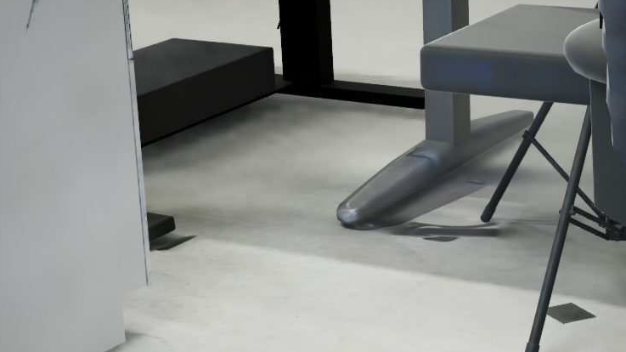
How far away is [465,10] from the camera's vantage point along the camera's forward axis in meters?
2.595

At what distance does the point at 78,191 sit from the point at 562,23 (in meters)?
0.753

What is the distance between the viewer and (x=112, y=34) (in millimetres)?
1898

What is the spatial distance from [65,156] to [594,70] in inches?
36.94

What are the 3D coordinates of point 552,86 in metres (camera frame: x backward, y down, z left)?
(-1.230, -0.072, -0.192)

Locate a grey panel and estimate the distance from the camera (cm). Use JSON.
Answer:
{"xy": [143, 222], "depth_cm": 198.8}

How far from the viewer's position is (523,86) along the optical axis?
124.3cm

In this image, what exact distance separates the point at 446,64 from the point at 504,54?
2.08 inches

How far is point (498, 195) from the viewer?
2.363 meters

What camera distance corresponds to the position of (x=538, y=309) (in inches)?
74.30

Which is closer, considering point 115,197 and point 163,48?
point 115,197

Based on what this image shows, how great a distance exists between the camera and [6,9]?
1748mm

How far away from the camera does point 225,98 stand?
2959mm

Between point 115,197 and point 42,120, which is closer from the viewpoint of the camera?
point 42,120

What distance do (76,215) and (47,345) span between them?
162 millimetres

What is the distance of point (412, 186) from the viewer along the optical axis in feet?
8.279

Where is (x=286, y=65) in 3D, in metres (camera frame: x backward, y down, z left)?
(-3.159, -0.226, 0.054)

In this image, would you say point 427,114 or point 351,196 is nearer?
point 351,196
